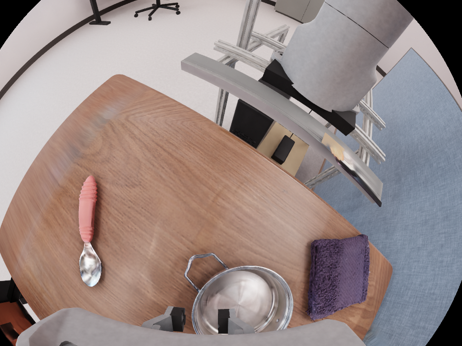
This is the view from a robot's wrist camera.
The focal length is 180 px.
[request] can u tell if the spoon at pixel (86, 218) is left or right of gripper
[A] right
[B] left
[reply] [B]
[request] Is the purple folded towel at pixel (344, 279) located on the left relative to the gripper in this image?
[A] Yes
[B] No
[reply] [B]
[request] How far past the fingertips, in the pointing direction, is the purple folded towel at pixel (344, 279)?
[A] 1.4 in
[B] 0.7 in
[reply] [A]
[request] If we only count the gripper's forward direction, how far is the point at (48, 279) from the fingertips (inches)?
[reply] 0.3 in
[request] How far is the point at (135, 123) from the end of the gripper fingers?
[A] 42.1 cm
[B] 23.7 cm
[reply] [B]
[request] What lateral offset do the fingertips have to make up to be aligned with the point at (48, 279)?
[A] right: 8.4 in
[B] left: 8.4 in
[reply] [B]
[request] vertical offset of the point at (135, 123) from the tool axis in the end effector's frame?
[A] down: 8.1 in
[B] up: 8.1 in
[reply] [B]
